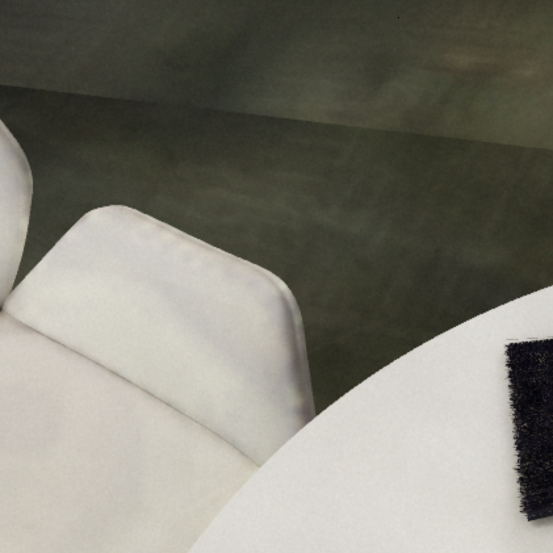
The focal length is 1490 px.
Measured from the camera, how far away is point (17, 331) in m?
1.571

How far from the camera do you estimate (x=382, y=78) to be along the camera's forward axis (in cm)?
258.2

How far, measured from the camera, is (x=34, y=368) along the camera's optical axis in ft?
4.980

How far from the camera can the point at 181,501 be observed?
135.0 cm

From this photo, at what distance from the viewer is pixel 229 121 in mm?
2571

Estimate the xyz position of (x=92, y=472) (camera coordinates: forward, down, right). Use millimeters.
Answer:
(1393, 182, -171)

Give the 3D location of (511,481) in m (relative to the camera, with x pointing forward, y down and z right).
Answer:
(0.943, 0.129, 0.148)

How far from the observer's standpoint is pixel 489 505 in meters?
0.932

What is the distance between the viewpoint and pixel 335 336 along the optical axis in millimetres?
2135

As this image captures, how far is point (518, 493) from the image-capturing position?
3.068 feet

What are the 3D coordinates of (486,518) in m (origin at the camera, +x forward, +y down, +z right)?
(0.925, 0.149, 0.130)

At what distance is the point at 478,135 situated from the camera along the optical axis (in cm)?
241.4
